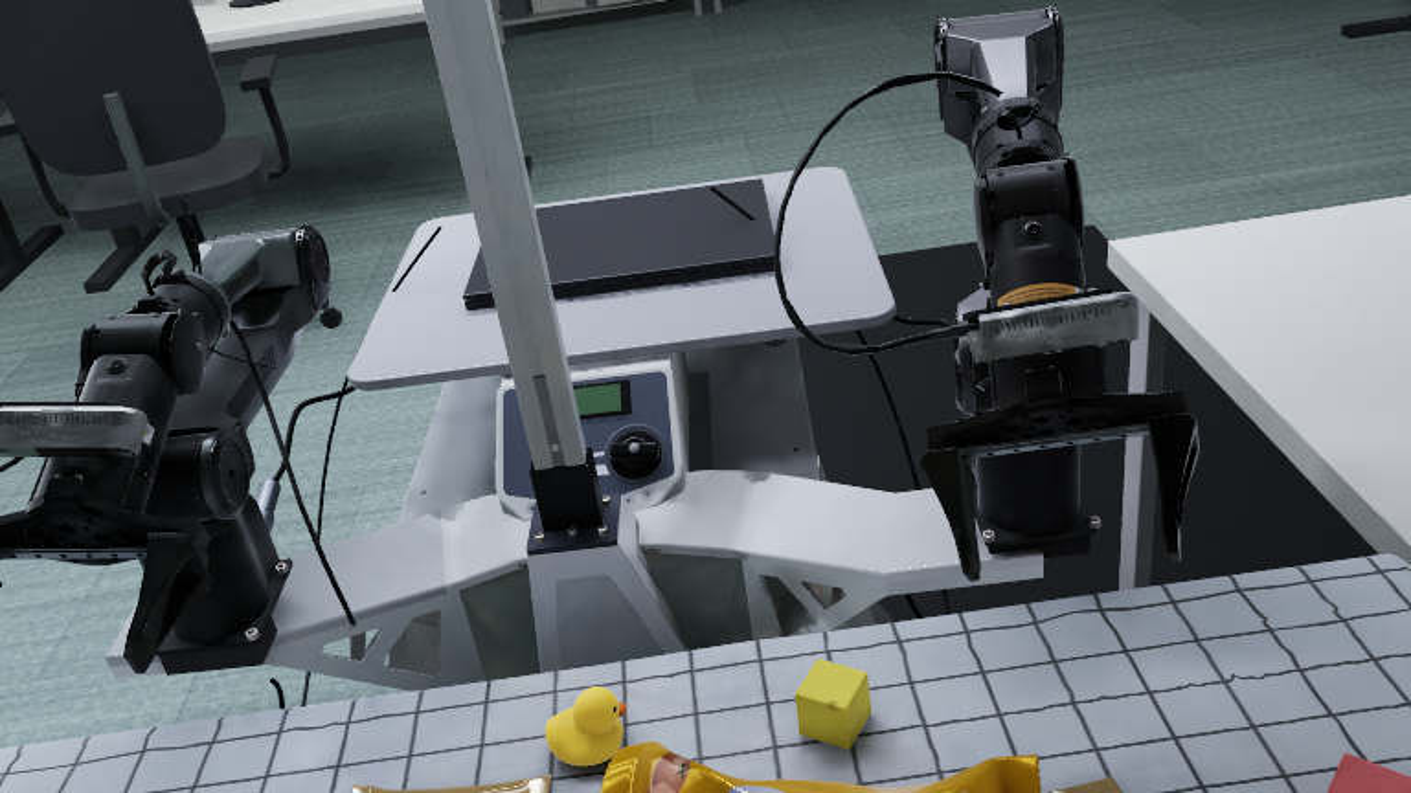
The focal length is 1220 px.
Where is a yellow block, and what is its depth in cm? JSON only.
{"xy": [825, 711], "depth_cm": 74.8}
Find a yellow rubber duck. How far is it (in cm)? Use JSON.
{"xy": [581, 729], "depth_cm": 77.0}
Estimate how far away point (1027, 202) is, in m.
0.743
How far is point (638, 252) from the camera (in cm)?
126.4
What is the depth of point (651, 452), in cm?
104.9
